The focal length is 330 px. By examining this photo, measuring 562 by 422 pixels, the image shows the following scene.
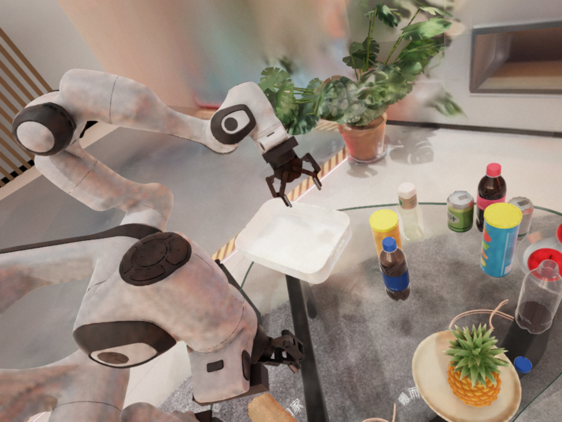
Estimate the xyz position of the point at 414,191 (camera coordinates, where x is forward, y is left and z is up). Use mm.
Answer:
(882, -352, 52)

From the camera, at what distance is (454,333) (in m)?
0.60

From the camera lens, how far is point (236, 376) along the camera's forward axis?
1.235ft

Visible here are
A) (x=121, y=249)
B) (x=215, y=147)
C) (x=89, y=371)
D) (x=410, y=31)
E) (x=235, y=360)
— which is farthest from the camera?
(x=410, y=31)

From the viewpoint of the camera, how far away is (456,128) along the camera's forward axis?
6.178ft

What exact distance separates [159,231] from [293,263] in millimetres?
692

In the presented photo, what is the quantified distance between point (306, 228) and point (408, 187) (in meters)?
0.41

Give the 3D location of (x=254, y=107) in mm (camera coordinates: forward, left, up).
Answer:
(823, 66, 255)

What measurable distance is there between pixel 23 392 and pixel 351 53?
6.212ft

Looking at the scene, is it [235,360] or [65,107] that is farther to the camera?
[65,107]

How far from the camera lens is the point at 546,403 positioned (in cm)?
93.9

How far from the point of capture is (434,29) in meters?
1.42

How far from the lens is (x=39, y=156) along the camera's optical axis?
774mm

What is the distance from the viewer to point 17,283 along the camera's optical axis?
0.42 metres

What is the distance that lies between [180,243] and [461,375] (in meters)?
0.53

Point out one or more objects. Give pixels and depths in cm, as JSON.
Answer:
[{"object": "pineapple", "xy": [484, 387], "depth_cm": 60.6}, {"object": "potted plant", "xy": [339, 98], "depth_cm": 132.9}, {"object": "blue chips can", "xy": [496, 243], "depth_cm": 76.1}, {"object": "white basket", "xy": [312, 242], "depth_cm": 113.1}, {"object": "clear bottle", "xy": [536, 314], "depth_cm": 66.9}]

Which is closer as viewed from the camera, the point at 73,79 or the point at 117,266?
the point at 117,266

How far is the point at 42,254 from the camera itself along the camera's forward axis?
0.42m
